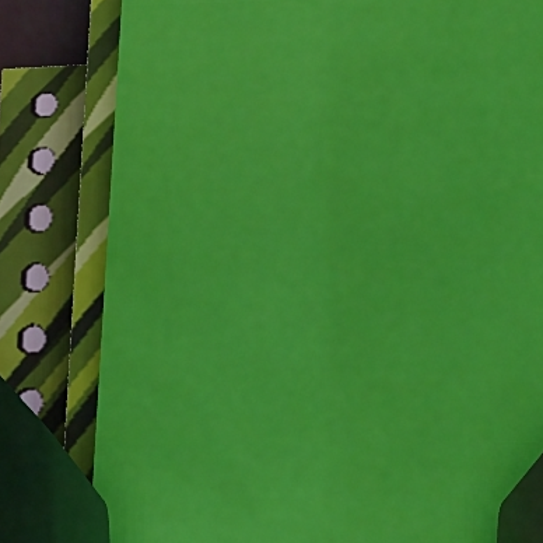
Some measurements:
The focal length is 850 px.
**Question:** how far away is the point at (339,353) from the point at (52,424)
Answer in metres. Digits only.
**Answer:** 0.035

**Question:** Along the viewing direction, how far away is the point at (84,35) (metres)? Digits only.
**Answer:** 0.113

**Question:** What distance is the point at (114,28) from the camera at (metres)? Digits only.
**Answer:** 0.105

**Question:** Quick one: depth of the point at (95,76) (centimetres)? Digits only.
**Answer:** 10.4

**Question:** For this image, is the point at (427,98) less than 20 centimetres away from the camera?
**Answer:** yes

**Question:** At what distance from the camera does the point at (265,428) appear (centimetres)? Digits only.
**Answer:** 9.2

